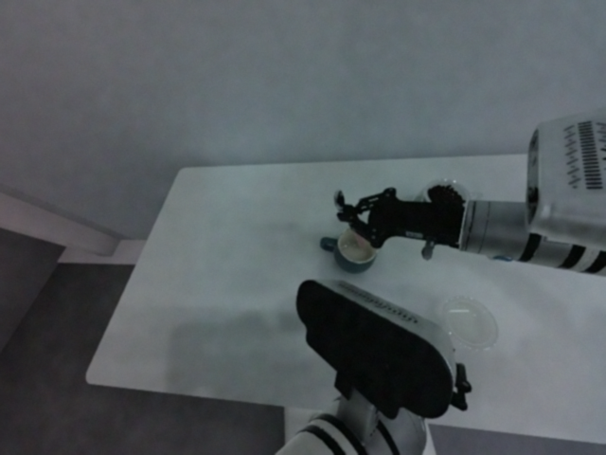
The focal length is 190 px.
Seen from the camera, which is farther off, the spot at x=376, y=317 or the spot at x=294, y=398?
Of the pair the spot at x=376, y=317 and the spot at x=294, y=398, the one farther out is the spot at x=294, y=398.

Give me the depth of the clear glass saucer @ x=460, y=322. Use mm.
The clear glass saucer @ x=460, y=322 sits 365 mm from the camera.

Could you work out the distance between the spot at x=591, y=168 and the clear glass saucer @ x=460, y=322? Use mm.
Measured point to point, the spot at x=591, y=168 and the clear glass saucer @ x=460, y=322 are 379 mm apart.

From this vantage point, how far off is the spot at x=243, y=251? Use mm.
Judging by eye, the spot at x=243, y=251 is 484 mm from the camera.

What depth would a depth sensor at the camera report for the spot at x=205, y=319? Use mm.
Seen from the camera, the spot at x=205, y=319 lies at a depth of 419 mm.

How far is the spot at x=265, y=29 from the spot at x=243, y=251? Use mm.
A straight line from the spot at x=265, y=29 to the spot at x=243, y=251 would be 459 mm long.

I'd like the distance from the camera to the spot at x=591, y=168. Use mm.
The distance from the camera to the spot at x=591, y=168 is 98 mm.

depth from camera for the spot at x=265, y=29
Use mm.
The z-distance from the camera to the spot at x=265, y=29 is 342 mm.

